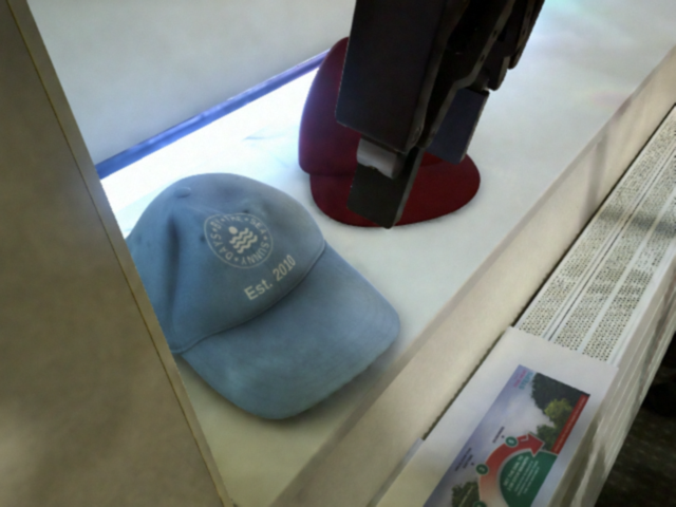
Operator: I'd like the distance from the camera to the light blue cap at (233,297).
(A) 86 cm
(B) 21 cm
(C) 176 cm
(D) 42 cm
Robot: D
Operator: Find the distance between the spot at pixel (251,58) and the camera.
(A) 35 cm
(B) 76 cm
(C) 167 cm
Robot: B
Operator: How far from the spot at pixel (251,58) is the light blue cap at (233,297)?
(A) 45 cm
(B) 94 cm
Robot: A
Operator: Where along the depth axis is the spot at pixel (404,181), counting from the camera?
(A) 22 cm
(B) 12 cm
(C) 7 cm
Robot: A
